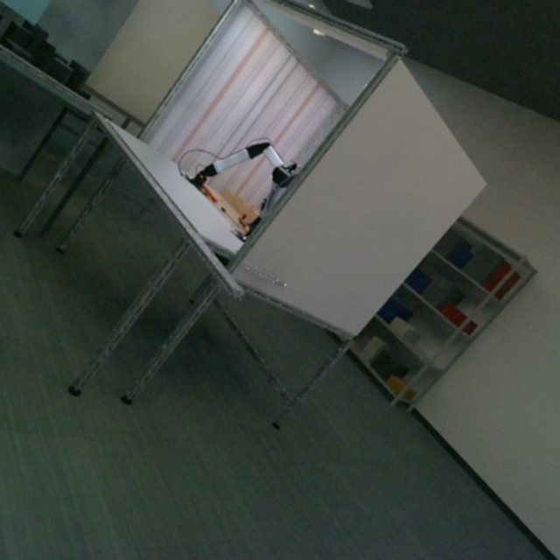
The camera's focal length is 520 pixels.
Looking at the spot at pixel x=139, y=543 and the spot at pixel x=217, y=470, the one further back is the spot at pixel x=217, y=470.
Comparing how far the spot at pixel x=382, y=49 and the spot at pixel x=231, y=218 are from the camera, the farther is the spot at pixel x=231, y=218.
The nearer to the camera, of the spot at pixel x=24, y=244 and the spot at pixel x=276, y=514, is the spot at pixel x=276, y=514.
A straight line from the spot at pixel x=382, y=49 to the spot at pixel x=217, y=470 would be 1.82 m long.
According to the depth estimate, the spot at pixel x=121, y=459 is 1.89 m from the camera.
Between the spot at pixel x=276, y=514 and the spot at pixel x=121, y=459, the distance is 0.77 m.
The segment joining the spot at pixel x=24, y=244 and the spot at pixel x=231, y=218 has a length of 1.12 m.
